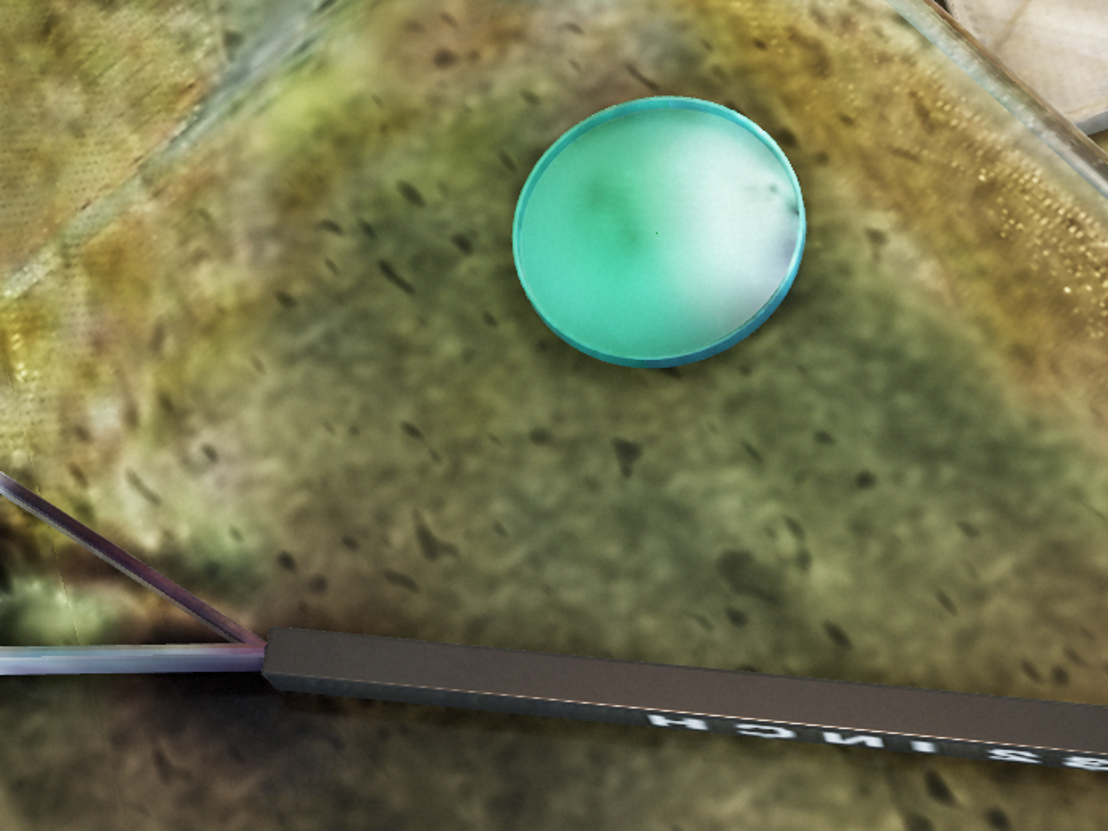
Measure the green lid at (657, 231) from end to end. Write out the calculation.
Actual size ≈ 8.7 cm
Endpoints: (512, 231), (805, 231)
Apparent size = 805 − 512 = 293 px
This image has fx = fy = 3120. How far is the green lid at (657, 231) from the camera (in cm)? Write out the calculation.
Depth = focal length × actual size / apparent size = 3120 × 8.7 / 293 = 92.6 cm
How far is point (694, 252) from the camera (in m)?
0.91
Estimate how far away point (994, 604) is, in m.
0.85
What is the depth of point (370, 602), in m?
0.88
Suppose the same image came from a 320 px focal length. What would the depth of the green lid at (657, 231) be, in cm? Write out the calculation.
Depth = focal length × actual size / apparent size = 320 × 8.7 / 293 = 9.5 cm
